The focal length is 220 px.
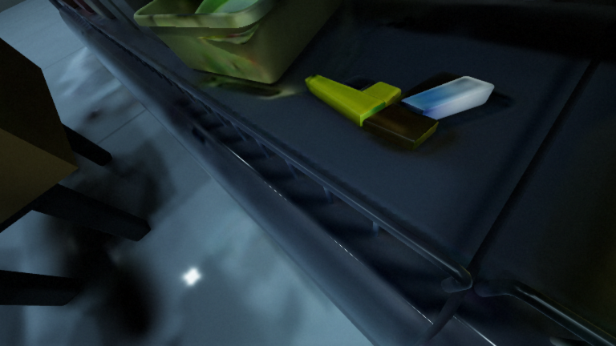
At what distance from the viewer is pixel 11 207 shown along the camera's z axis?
7.28 inches

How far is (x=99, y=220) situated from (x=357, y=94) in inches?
13.86

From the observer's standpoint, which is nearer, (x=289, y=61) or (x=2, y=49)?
(x=289, y=61)

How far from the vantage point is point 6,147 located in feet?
0.546

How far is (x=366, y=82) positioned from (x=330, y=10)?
13.6 centimetres

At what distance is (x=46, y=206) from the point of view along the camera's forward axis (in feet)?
0.780

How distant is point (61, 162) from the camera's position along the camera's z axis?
193 millimetres

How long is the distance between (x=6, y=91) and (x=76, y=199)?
0.400 feet

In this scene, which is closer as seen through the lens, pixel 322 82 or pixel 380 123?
pixel 380 123

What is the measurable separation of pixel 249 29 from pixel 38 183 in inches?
8.86

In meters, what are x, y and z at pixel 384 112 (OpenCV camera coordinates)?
(0.052, -0.041, 0.147)

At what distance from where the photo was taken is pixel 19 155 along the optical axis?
17.3 centimetres

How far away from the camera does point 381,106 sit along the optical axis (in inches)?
5.94

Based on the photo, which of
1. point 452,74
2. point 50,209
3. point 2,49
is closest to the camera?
point 452,74

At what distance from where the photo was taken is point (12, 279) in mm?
258

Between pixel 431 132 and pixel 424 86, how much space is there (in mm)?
41

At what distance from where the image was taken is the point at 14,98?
0.213m

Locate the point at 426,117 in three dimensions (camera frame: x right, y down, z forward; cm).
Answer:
(7.5, -3.5, 13.7)

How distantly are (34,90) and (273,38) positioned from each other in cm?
33.2

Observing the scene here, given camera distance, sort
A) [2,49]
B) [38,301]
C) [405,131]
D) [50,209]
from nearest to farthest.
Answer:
[405,131] → [50,209] → [38,301] → [2,49]

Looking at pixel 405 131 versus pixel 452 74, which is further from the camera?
pixel 452 74

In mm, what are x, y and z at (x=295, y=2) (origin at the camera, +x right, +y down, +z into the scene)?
(-11, -147, 187)

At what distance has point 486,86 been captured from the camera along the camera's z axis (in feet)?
0.438
